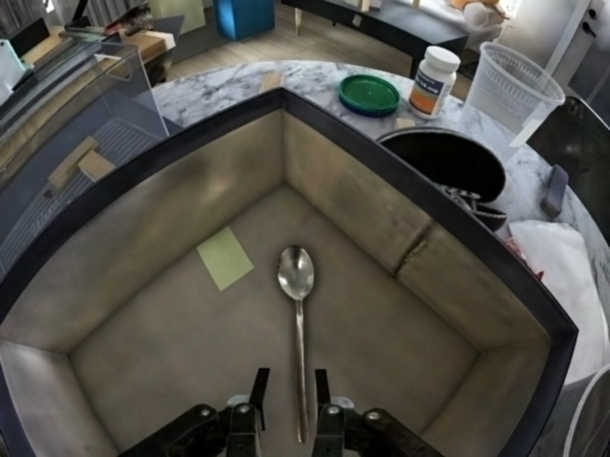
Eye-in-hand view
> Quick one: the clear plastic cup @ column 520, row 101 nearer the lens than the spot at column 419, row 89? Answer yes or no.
Yes
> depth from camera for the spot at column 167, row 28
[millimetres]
I'd estimate 857 mm.
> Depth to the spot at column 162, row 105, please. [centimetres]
It's roughly 37 cm from the lens.
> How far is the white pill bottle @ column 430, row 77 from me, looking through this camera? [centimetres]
I'd estimate 31 cm.
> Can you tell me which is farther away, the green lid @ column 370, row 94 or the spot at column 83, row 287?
It's the green lid @ column 370, row 94.
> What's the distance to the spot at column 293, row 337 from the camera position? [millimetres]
221 mm or so.
